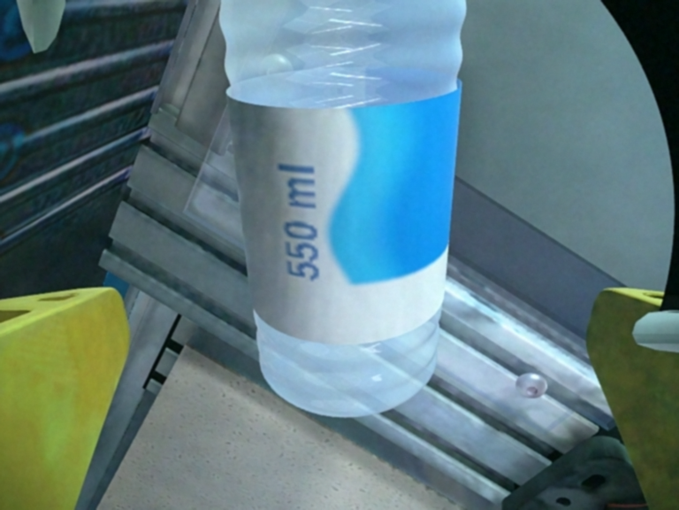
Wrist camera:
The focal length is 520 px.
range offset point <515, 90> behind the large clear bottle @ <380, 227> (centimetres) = 3.5
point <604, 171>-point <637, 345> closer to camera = point <637, 345>
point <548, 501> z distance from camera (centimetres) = 22.3
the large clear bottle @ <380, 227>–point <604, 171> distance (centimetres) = 8.9
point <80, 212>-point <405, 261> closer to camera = point <405, 261>
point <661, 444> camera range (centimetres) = 8.3
